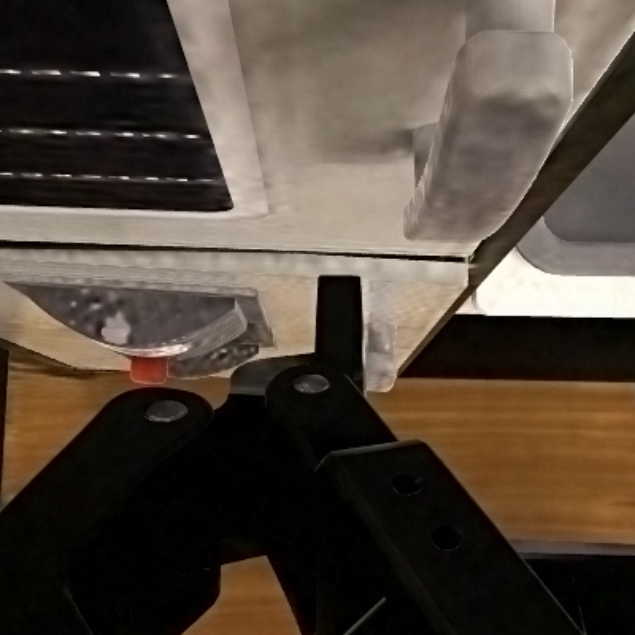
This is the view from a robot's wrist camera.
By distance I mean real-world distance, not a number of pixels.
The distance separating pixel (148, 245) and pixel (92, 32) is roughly 185 millimetres.
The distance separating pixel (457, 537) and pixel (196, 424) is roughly 38 millimetres.
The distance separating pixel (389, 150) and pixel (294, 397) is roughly 135 millimetres.
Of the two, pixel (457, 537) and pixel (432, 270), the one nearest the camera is pixel (457, 537).
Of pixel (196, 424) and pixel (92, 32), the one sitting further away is pixel (92, 32).
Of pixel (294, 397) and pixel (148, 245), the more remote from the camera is pixel (148, 245).
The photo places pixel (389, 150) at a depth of 242 millimetres.
